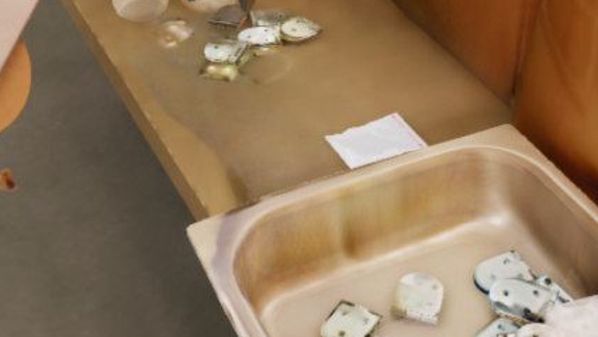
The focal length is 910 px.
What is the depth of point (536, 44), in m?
0.697
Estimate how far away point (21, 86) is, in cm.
36.7
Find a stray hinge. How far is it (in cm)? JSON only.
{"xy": [221, 47], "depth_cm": 90.1}
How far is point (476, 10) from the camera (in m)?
0.801
